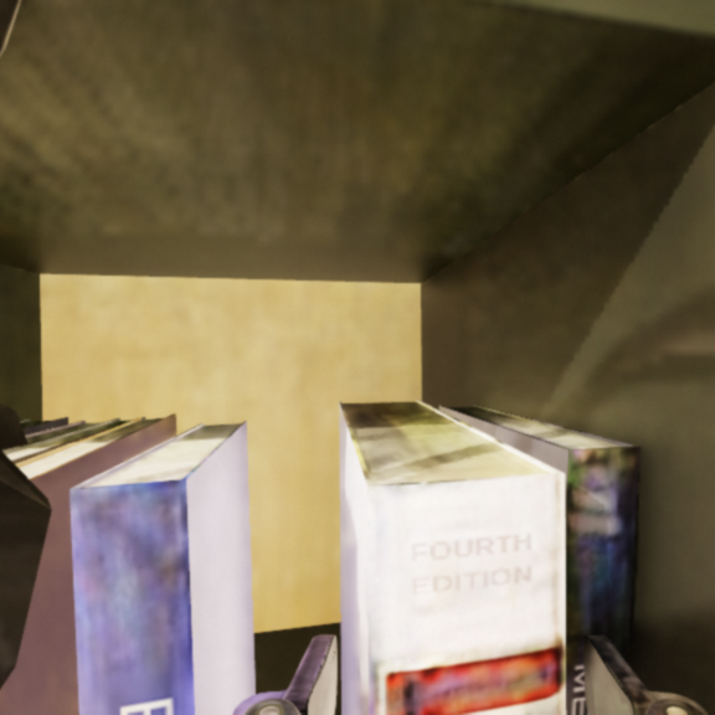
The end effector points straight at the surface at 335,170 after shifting 4.5 centimeters left and 16.9 centimeters up.
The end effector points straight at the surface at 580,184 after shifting 4.9 centimeters right and 16.5 centimeters up.
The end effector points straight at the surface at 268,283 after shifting 16.6 centimeters left and 20.5 centimeters up.
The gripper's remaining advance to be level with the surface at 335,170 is 0.5 centimeters.
